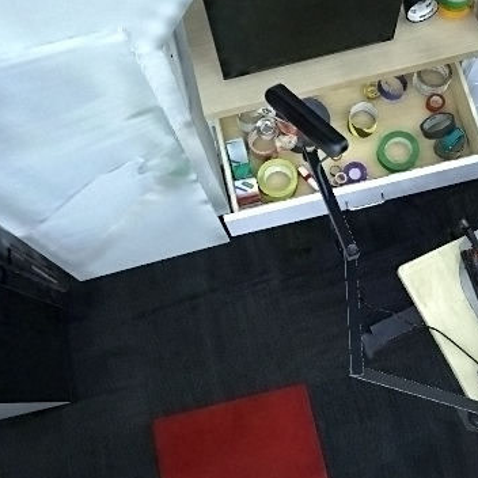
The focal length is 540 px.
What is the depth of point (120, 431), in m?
2.122
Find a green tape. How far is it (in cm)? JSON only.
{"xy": [405, 139], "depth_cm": 153.6}
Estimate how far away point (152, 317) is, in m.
2.221
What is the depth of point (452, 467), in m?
2.031
